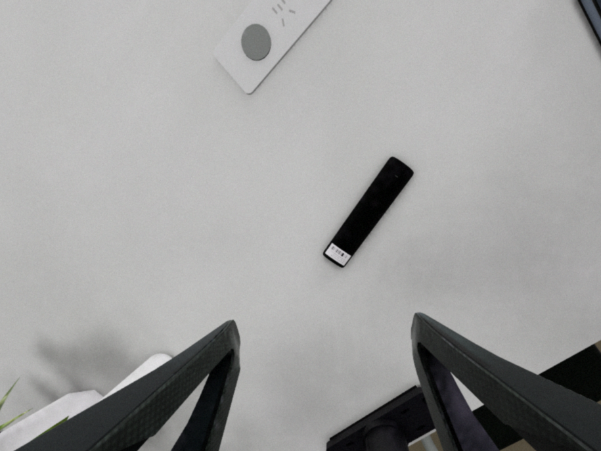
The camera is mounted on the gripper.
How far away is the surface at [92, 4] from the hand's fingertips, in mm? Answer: 438 mm
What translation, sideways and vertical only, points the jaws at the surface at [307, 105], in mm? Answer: 12 mm to the left and 119 mm up
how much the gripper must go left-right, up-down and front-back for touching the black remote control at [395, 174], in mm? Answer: 91 mm to the right, 45 mm up and 195 mm forward
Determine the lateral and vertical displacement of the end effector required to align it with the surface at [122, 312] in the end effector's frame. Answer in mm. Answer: 312 mm to the left and 161 mm down
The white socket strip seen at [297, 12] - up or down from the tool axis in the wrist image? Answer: up
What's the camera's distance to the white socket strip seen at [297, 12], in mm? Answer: 229 mm
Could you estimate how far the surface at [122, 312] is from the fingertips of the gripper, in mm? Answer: 401 mm
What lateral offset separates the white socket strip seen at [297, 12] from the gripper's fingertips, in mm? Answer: 22 mm to the left
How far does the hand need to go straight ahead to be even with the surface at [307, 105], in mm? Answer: 234 mm
